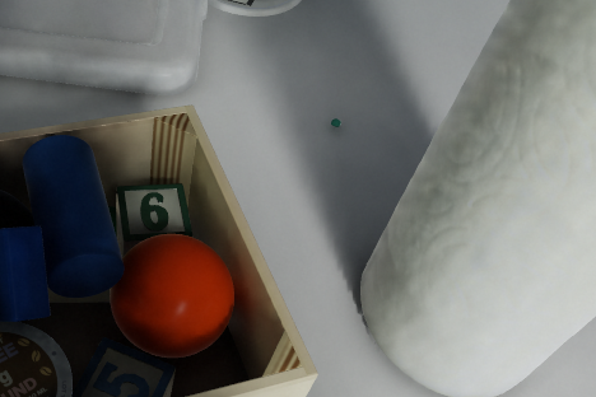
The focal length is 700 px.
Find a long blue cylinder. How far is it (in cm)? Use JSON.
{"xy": [78, 241], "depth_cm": 24.9}
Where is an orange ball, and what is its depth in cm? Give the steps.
Pixel: (171, 286)
Edges: (150, 353), (196, 239)
Apparent size = √((196 - 150)² + (353 - 239)²) = 123 px
True size ≈ 4.8 cm
Depth = focal length · true size / apparent size = 700 · 4.8 / 123 = 27.3 cm
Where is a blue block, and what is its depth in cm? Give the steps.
Pixel: (4, 256)
Edges: (10, 227), (20, 320)
Apparent size = √((20 - 10)² + (320 - 227)²) = 94 px
True size ≈ 3.1 cm
Depth = focal length · true size / apparent size = 700 · 3.1 / 94 = 23.1 cm
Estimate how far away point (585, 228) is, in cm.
20.9
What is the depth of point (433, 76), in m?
0.424
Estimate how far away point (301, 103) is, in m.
0.397
